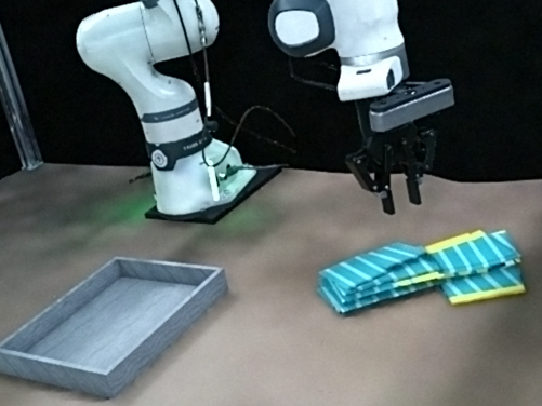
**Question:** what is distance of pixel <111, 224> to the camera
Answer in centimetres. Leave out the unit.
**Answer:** 161

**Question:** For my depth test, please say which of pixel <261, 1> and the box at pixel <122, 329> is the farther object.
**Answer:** pixel <261, 1>

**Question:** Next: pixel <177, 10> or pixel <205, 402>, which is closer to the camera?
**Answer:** pixel <205, 402>

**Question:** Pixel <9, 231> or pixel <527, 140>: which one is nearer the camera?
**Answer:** pixel <527, 140>

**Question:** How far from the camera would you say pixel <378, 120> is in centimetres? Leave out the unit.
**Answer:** 103

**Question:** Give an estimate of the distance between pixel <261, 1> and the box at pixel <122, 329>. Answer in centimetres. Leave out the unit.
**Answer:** 71

